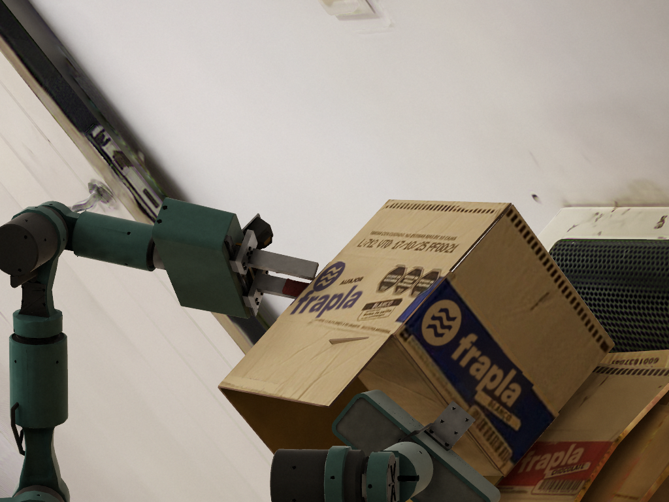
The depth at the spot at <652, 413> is 7.5 feet.
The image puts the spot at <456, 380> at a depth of 7.4 feet.
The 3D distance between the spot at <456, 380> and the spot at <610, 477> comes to 0.5 feet.
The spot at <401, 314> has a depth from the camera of 7.4 feet.
